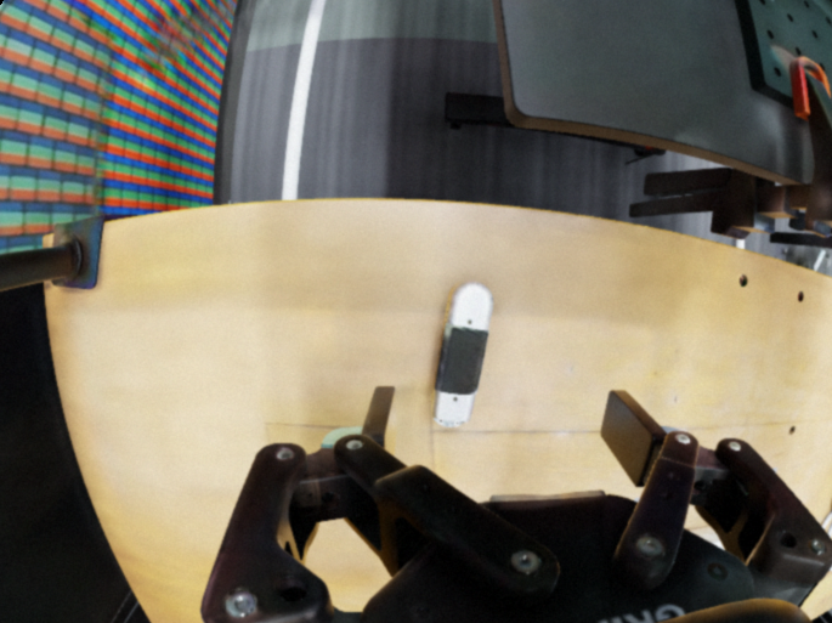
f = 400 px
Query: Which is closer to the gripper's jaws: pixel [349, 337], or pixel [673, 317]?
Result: Pixel [349, 337]
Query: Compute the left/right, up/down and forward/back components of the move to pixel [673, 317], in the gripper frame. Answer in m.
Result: 0.137 metres right, then 0.012 metres up, then 0.085 metres forward
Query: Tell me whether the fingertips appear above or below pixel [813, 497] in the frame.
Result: Above
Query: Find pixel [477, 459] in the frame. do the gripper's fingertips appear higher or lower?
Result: Higher
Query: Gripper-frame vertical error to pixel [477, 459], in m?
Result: 0.085 metres down
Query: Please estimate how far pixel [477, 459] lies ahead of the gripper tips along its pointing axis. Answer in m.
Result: 0.074 metres
